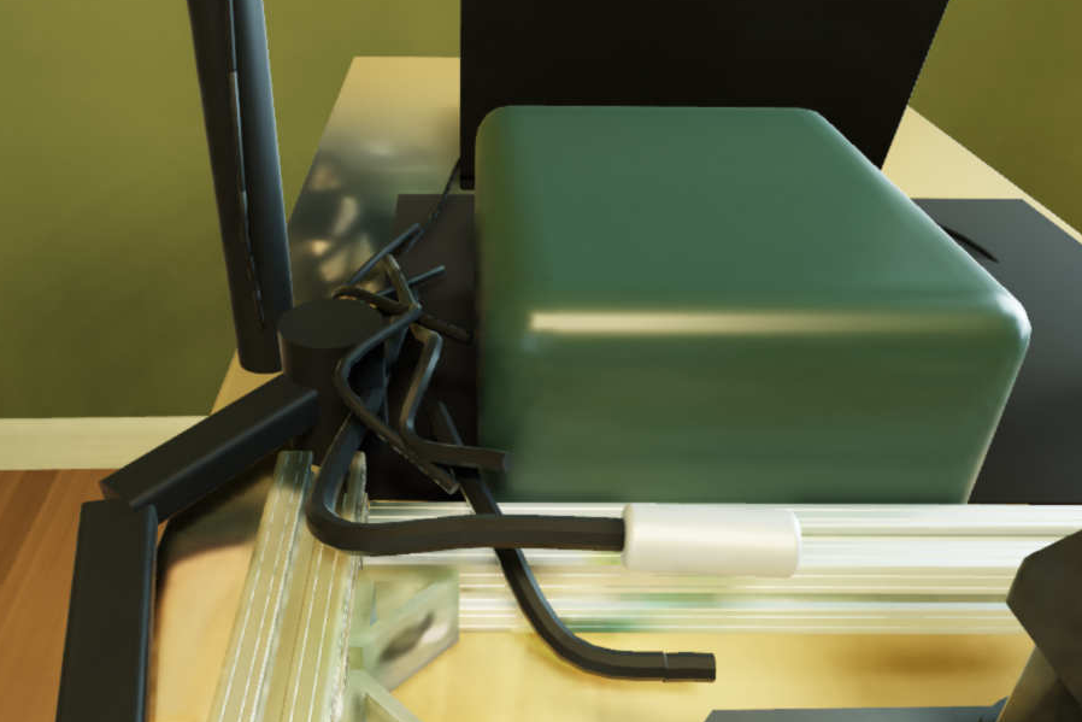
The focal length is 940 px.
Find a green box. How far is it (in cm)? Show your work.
Position in the image: (888, 359)
Endpoints: (475, 304), (1022, 306)
Apparent size = √((1022 − 475)² + (306 − 304)²) = 547 px
Physical size ≈ 20.4 cm
Depth = focal length × physical size ÷ apparent size = 940 × 20.4 ÷ 547 = 35.1 cm
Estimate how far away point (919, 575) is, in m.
0.357
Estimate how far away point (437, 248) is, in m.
0.677
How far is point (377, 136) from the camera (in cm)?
89.2
